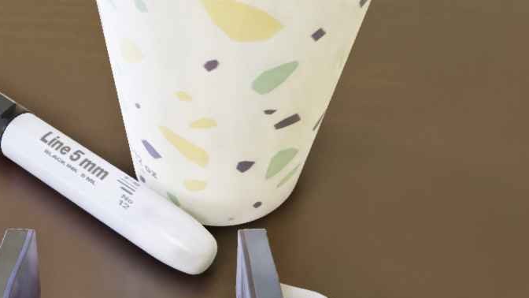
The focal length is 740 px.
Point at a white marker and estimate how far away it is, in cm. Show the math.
Position in the image: (90, 182)
Opposite edges: (94, 216), (124, 172)
Apparent span = sqrt((124 - 94)^2 + (216 - 172)^2) = 53 px
True span ≈ 1.7 cm
Distance from the camera = focal length * true span / apparent span = 740 * 1.7 / 53 = 23.7 cm
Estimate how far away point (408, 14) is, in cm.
31.2
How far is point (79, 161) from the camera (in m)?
0.244
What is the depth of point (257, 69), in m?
0.181
